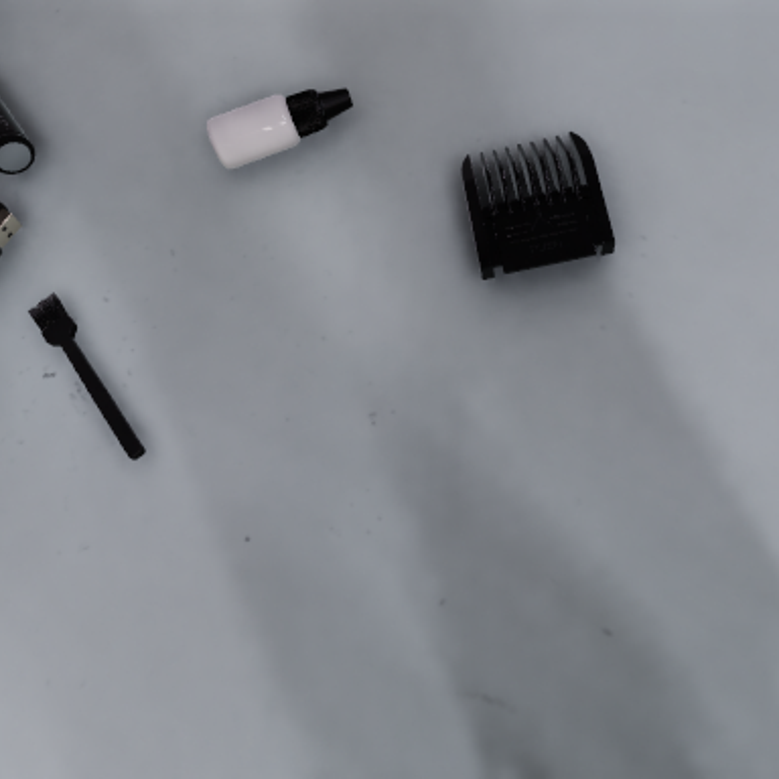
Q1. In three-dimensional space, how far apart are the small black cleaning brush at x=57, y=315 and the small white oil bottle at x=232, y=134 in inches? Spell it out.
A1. four inches

